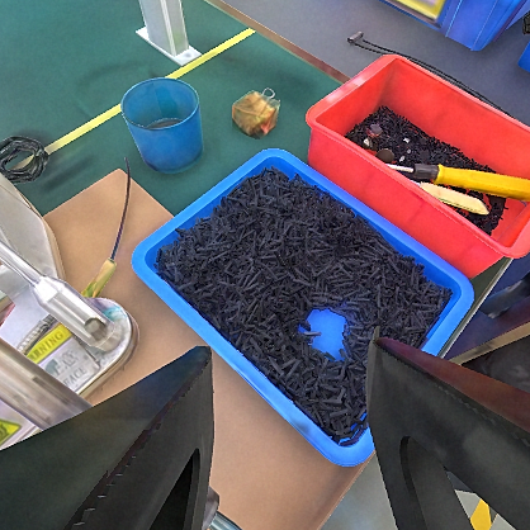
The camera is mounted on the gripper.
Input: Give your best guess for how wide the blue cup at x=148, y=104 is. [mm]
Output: 64
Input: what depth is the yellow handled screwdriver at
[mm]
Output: 320
